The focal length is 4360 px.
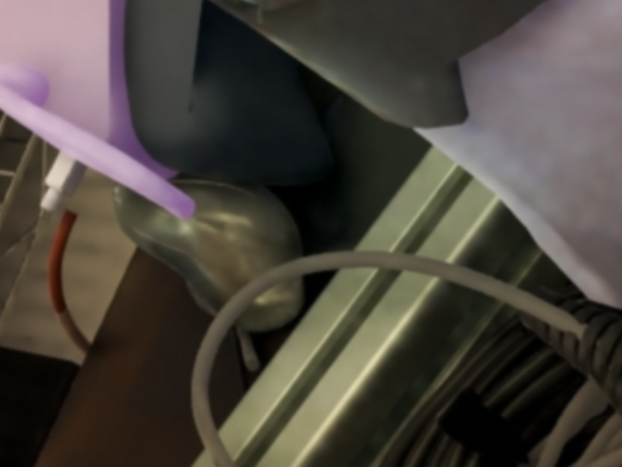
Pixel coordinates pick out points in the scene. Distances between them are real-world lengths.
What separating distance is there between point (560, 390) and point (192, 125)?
0.165 metres

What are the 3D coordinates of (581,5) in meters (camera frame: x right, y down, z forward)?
(0.064, -0.053, 1.024)

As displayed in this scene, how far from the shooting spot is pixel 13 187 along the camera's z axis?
2460 millimetres

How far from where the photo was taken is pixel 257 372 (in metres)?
1.313

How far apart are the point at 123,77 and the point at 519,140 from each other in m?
0.273

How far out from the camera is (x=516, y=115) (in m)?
1.048

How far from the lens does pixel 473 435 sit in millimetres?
1157

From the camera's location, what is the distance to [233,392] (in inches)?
51.84

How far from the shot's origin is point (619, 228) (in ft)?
3.543

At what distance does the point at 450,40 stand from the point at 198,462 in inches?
9.72

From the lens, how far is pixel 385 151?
131.3 centimetres

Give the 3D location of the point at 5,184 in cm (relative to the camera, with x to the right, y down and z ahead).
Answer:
(-19.0, -3.1, 270.9)

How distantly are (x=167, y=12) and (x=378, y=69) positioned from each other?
0.913 feet

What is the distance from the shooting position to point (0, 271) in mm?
2673

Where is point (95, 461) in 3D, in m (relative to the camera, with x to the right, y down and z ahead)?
(-0.067, 0.070, 1.349)

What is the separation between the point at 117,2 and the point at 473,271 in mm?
208

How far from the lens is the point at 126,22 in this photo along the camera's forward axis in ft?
4.324
